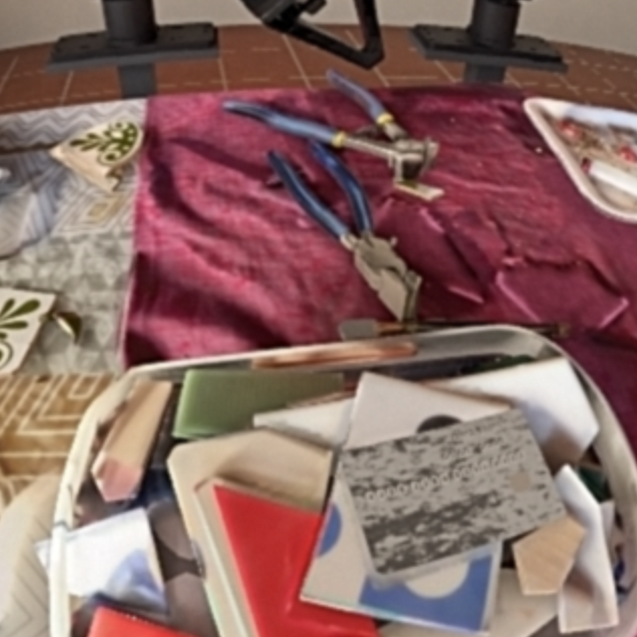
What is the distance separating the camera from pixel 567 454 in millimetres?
233

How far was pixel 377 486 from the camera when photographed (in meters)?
0.204

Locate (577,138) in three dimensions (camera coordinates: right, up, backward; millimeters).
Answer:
(270, 177, -530)

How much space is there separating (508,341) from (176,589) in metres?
0.195

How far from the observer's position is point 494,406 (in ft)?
0.779

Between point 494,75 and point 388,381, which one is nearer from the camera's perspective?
point 388,381

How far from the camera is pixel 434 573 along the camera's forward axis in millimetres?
185

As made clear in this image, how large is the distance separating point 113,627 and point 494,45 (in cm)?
72.8

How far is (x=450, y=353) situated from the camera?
28.4 cm

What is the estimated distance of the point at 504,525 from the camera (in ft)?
0.652

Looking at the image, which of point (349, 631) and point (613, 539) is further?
point (613, 539)

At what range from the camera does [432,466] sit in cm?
21.3

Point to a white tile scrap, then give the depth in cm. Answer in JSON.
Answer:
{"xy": [579, 611], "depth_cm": 18.9}

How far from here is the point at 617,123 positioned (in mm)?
558

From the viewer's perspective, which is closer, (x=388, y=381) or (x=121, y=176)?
(x=388, y=381)

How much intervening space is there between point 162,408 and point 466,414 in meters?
0.128

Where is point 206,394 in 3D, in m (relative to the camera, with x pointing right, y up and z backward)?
(-0.047, -0.032, -0.241)

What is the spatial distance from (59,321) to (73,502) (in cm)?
14.6
